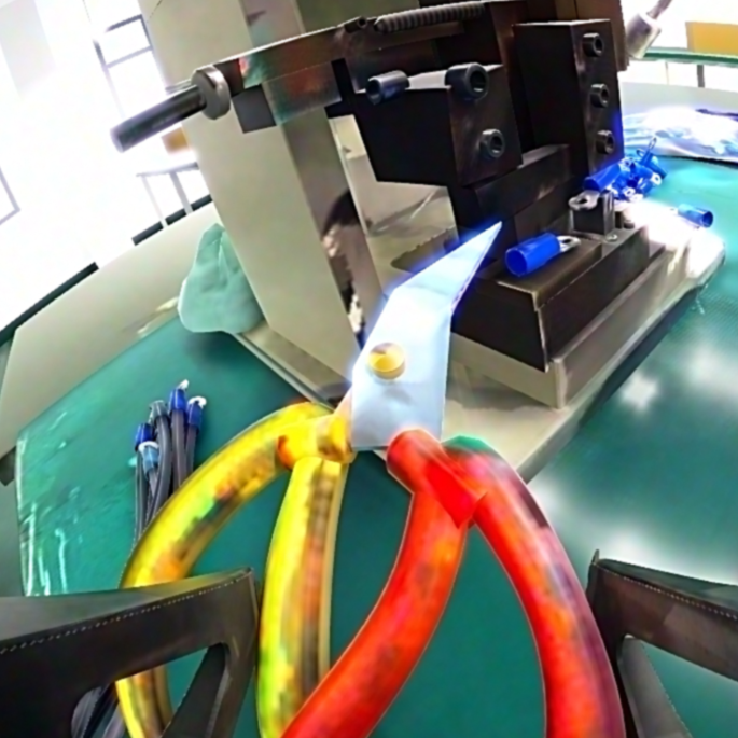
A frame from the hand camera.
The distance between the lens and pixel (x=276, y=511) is 24.1 centimeters.
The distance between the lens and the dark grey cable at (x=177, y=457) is 27.2 centimeters.
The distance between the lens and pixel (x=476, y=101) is 12.4 centimeters.
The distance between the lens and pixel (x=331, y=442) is 9.6 centimeters.
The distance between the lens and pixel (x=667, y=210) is 27.7 centimeters.
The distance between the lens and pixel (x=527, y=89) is 15.5 centimeters.
